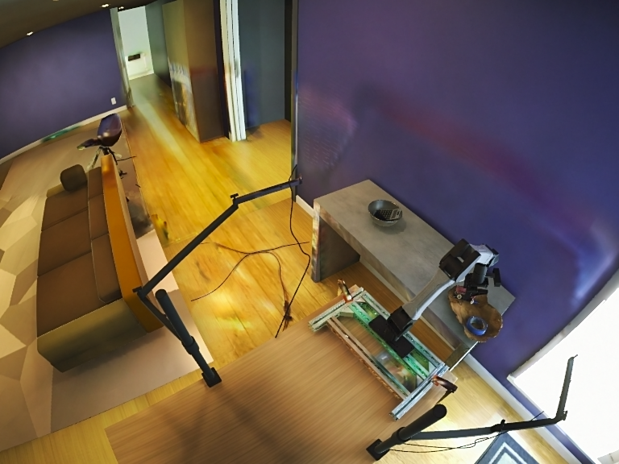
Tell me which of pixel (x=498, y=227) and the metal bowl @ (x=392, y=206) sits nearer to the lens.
pixel (x=498, y=227)
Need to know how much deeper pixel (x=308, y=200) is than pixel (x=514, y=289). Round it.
1.5m
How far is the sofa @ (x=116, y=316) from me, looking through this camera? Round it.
1.6m
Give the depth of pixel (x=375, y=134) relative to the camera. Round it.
1.8m
